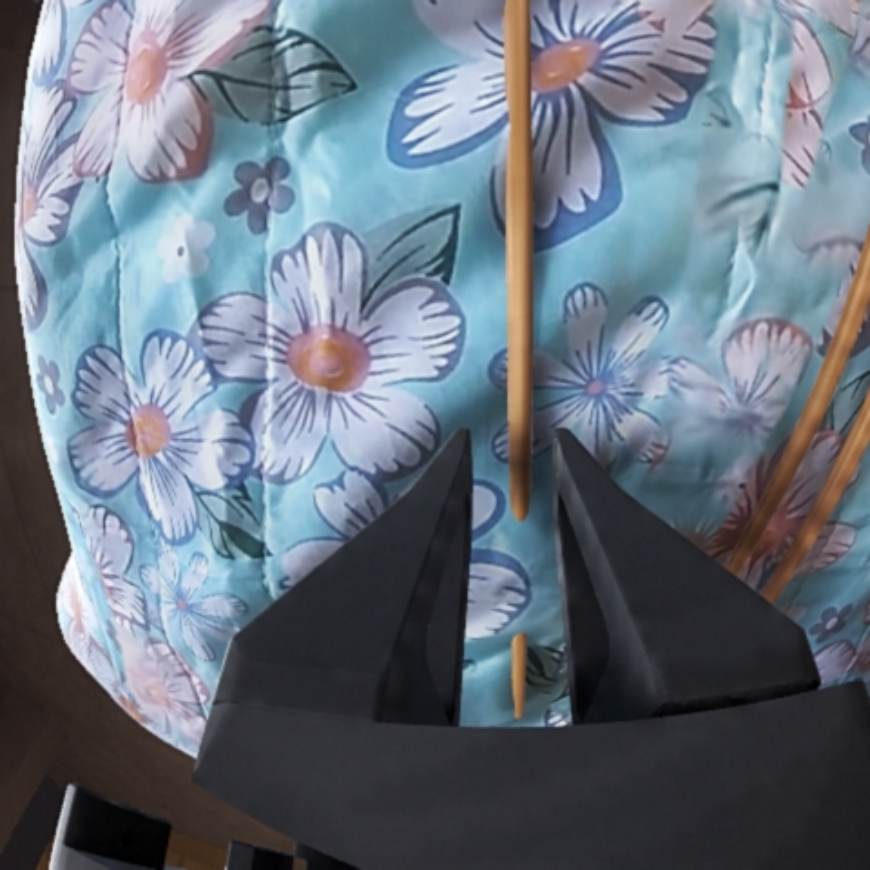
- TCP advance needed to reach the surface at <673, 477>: 0.7 cm.
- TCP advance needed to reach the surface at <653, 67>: 3.5 cm.
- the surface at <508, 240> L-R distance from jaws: 0.1 cm left.
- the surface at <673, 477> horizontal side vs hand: Right.
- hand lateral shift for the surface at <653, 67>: 3.2 cm right.
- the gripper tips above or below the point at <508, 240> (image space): Below.
